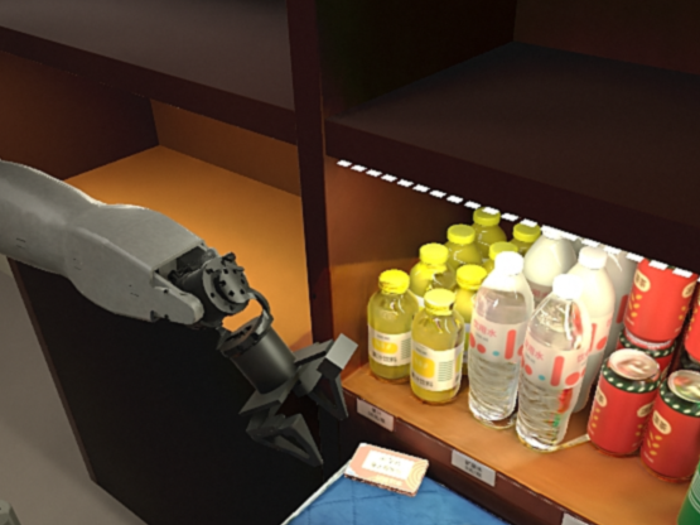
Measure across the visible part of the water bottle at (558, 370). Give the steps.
Real span ≈ 7.0 cm
Endpoints: (521, 363), (583, 376)
Span in pixels = sqrt((583 - 521)^2 + (376 - 363)^2) = 63 px
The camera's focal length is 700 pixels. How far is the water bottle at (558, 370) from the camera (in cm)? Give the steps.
Depth = focal length * real span / span in pixels = 700 * 7.0 / 63 = 77.8 cm
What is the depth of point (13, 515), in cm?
135.1
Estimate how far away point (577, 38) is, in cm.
90.5
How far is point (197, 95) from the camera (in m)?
0.821
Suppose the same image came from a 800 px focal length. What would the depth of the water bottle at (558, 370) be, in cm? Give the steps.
Depth = focal length * real span / span in pixels = 800 * 7.0 / 63 = 88.9 cm
